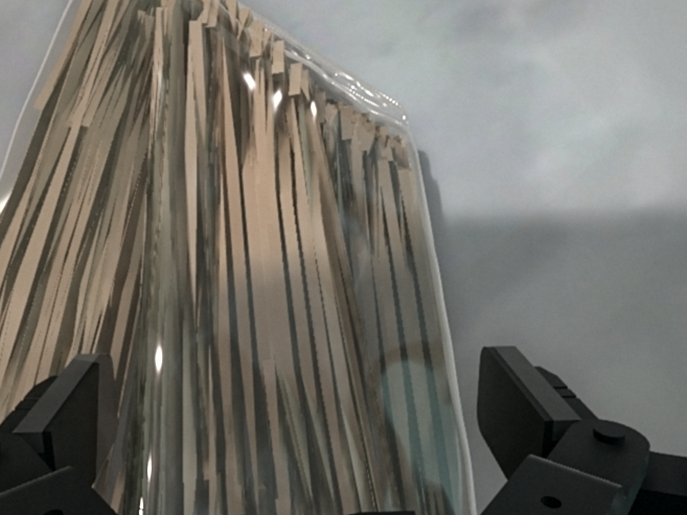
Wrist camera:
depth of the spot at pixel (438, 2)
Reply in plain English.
The distance from the camera to the spot at pixel (438, 2) comes out to 178 millimeters.
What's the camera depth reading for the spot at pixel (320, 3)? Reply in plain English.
The camera is separated from the spot at pixel (320, 3) by 175 millimeters.
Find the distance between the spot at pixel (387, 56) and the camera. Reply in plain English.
The spot at pixel (387, 56) is at a depth of 177 millimeters.
